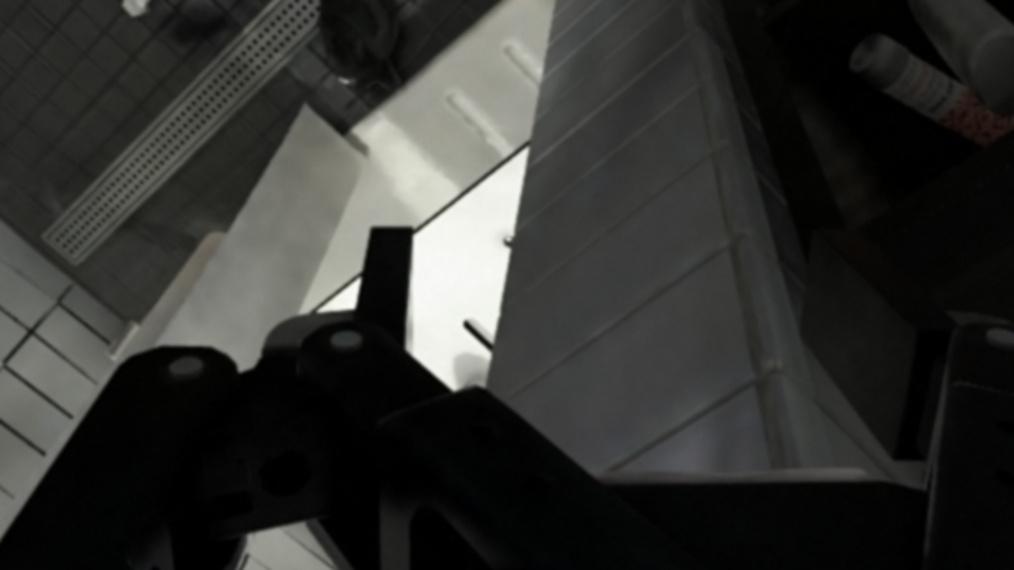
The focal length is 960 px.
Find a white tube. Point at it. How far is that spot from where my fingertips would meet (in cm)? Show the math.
Where the fingertips would meet: pixel (602, 265), depth ≈ 17.4 cm
White tube: pixel (976, 41), depth ≈ 43.3 cm
Ahead = object depth − fingertip depth = 43.3 − 17.4 = 25.9 cm
Right of the fingertips ≈ 20.0 cm
Down from the fingertips ≈ -7.1 cm
Distance = √(ahead² + right² + down²) = √(25.9² + 20.0² + (-7.1)²) = 33.5 cm
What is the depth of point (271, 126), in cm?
135.5
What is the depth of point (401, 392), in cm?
10.7
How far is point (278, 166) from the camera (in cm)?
115.3
